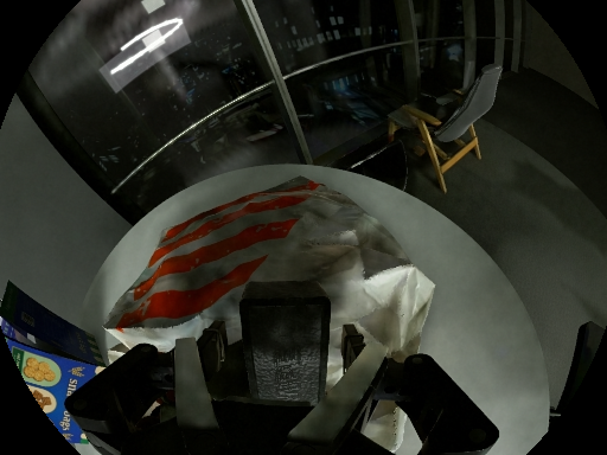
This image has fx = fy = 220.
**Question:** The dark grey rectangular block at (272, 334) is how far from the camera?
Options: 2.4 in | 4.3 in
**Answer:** 4.3 in

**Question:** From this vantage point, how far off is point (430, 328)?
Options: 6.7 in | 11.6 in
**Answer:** 6.7 in

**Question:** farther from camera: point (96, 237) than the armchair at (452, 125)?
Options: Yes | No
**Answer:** No

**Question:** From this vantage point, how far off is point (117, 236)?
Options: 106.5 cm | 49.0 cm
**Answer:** 106.5 cm

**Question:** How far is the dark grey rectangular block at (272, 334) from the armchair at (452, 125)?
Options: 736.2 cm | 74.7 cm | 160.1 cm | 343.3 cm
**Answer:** 160.1 cm

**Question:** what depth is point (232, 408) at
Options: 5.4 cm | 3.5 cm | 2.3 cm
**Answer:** 5.4 cm

